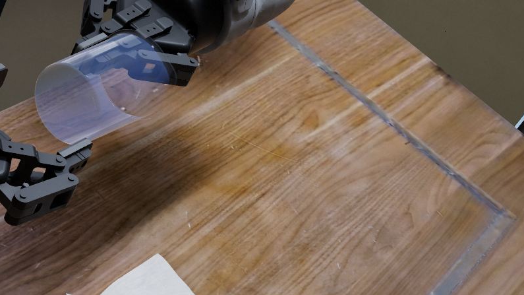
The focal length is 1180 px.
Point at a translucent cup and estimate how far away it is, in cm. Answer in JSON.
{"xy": [125, 61], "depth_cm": 95.9}
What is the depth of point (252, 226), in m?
1.297
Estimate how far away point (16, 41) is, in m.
2.843
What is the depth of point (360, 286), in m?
1.307
